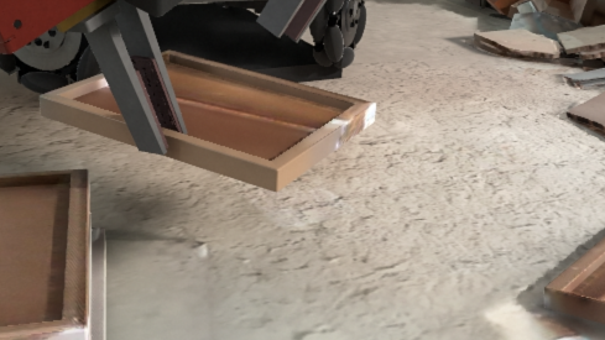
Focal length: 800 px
How far away does the spot at pixel (590, 266) sit from the point where this was shot? In cm, please.
53.1
Range to the spot at pixel (537, 5)? In cm, please.
120.0
distance camera the spot at pixel (136, 1)
In cm, please.
41.3
Estimate the camera's range to the spot at pixel (582, 110). In cm, please.
85.1
the depth at the spot at pixel (10, 338)? In cm, please.
36.4
How far would I have to move to get from the spot at pixel (537, 5) to the spot at pixel (10, 338) in a straight line? In cm, please.
102.4
Compare the depth of the spot at pixel (601, 313) and the spot at pixel (306, 99); which is closer to the camera?
spot at pixel (601, 313)
